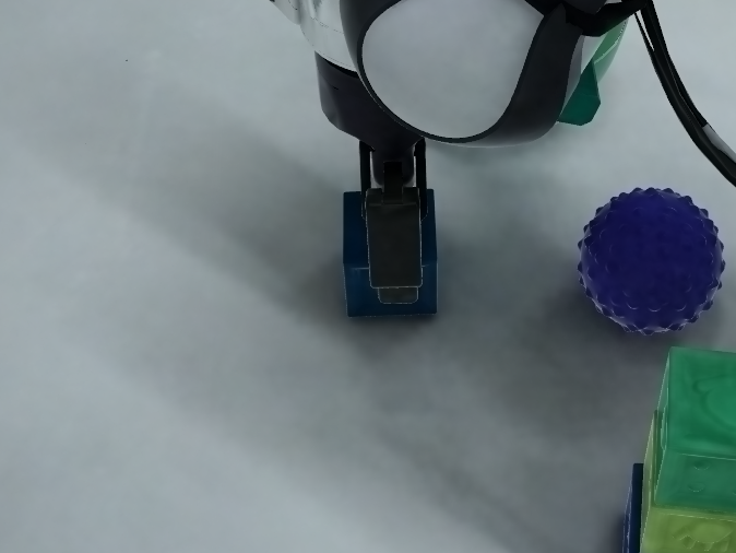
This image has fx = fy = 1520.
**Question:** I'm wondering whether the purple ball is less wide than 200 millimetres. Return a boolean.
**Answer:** true

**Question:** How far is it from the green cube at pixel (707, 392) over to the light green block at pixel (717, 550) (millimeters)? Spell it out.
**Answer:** ninety-five millimetres

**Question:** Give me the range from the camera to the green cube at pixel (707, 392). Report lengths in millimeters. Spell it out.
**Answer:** six hundred eighty-five millimetres

